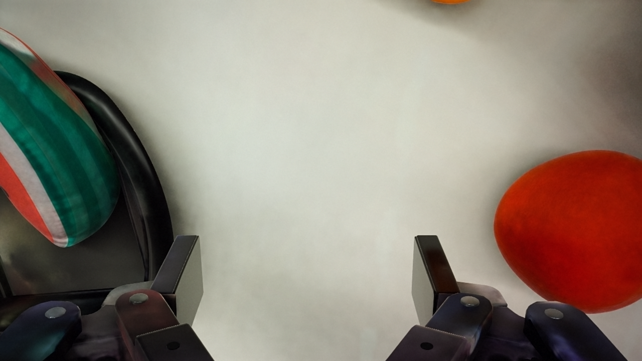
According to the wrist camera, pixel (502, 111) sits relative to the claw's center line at 20 millimetres up.
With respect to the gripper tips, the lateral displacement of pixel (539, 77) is 112 millimetres to the right.
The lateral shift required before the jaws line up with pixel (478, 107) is 84 millimetres to the right.
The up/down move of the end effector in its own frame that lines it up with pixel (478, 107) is 21 millimetres up.
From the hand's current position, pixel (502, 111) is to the right.
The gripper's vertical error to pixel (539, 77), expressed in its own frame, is 37 millimetres up.
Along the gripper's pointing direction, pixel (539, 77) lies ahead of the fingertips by 122 millimetres.
